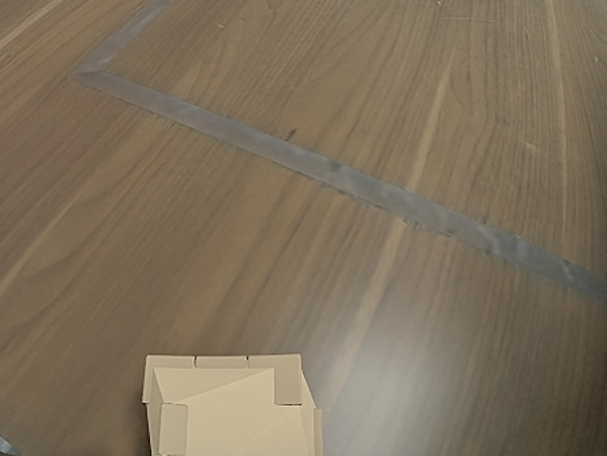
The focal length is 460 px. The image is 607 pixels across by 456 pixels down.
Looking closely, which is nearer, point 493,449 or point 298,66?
point 493,449

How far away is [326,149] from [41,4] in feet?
0.980

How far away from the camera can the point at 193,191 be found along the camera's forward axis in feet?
0.845

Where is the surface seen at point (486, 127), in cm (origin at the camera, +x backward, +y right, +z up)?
(-31.5, 13.4, 6.8)

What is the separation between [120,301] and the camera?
0.219m

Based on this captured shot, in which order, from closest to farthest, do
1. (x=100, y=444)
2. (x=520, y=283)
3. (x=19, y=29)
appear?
(x=100, y=444) → (x=520, y=283) → (x=19, y=29)

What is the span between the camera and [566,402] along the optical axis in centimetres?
21.8

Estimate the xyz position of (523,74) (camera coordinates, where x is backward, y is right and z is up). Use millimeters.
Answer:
(-357, 194, 124)

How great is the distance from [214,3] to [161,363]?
1.034 feet

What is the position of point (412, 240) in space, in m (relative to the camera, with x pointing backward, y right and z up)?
(-0.259, 0.062, -0.008)

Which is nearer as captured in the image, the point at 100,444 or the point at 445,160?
the point at 100,444

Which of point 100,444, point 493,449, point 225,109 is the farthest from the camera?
point 225,109

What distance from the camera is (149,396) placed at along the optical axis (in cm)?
14.8

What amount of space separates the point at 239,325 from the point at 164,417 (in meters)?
0.086

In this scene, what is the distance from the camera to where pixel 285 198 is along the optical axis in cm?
26.3

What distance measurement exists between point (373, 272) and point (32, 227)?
0.627 ft

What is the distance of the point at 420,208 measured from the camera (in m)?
0.271

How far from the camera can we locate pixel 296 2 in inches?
14.56

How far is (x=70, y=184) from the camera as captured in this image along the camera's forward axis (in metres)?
0.248

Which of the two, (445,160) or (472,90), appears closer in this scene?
(445,160)

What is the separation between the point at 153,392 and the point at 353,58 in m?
0.280

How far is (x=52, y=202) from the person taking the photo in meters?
0.241

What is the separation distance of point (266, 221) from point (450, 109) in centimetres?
16.5
